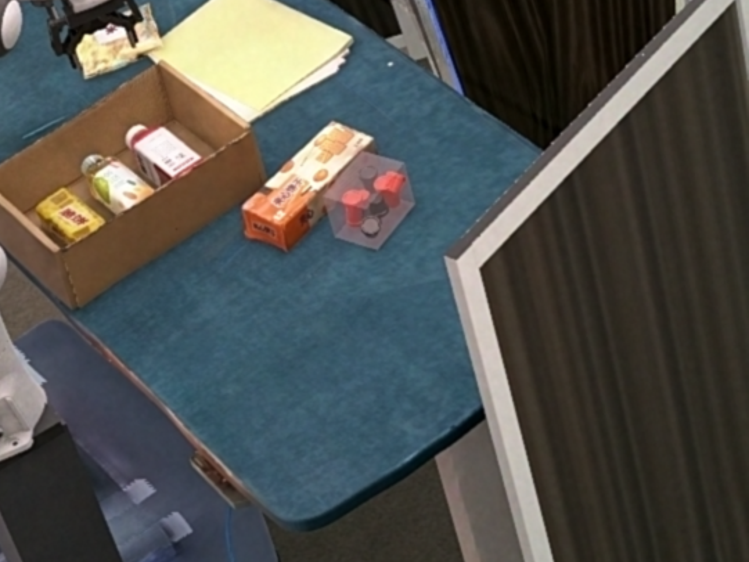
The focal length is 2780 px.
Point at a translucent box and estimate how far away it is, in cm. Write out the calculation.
Location: (359, 193)
Opposite edges: (338, 237), (400, 162)
Size in the image = √((400 - 338)² + (237 - 162)²) = 97 px
Real size ≈ 14.9 cm
Depth = focal length × real size / size in the image = 2780 × 14.9 / 97 = 427.0 cm
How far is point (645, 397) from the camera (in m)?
2.972
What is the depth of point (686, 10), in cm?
279.9
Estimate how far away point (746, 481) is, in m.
3.214
